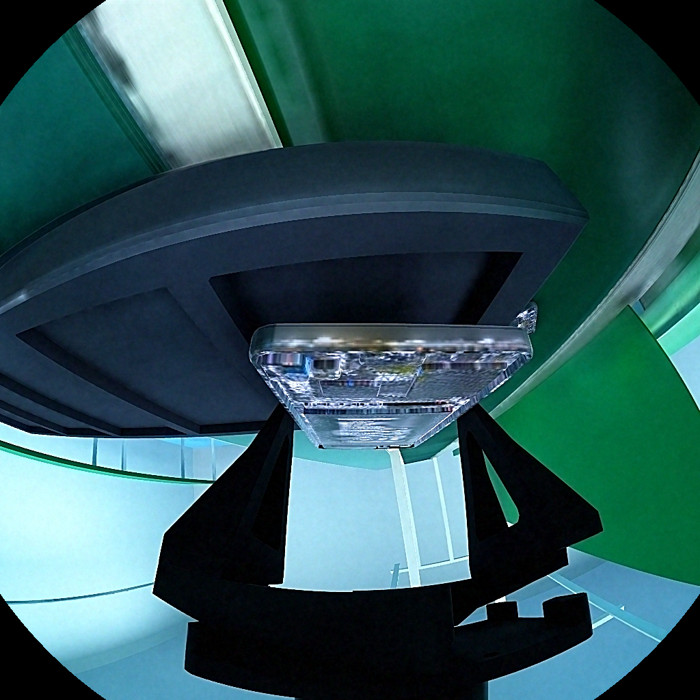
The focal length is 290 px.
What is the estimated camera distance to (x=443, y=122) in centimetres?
9.9

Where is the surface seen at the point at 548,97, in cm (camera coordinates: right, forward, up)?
(9.3, 7.8, 11.9)

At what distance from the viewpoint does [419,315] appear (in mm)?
109

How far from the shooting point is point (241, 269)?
6.4 centimetres

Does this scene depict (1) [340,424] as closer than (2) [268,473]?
No

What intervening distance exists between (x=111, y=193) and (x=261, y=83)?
75mm

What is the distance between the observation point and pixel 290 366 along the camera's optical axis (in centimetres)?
6.8

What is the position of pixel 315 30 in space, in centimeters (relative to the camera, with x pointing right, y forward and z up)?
(-1.2, 5.8, 11.2)

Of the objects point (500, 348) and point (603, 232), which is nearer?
point (500, 348)

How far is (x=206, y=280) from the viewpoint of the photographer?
6.5cm

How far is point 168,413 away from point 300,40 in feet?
0.730

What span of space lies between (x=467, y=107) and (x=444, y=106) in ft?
0.036

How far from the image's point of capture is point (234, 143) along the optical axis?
0.085 metres

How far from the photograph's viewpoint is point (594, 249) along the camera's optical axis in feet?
0.597

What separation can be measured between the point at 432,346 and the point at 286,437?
0.076 meters

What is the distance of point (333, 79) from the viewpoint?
0.258 feet

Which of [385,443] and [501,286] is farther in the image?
[385,443]

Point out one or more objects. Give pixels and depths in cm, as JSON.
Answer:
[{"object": "phone", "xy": [370, 384], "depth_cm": 8.4}]
